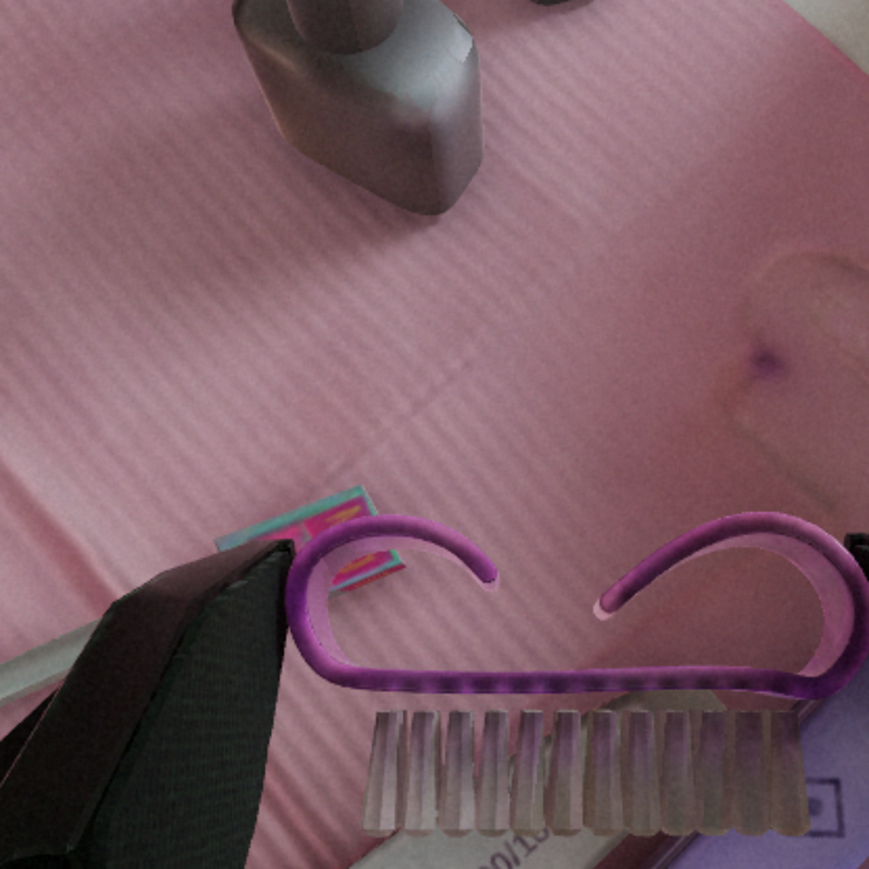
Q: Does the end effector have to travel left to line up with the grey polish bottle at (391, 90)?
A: yes
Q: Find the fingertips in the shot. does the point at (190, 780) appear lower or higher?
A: In the shot, the point at (190, 780) appears lower than the fingertips.
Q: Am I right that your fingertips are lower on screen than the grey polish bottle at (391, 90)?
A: Yes.
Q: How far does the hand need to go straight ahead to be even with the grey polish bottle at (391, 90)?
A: The grey polish bottle at (391, 90) is 53 mm ahead.
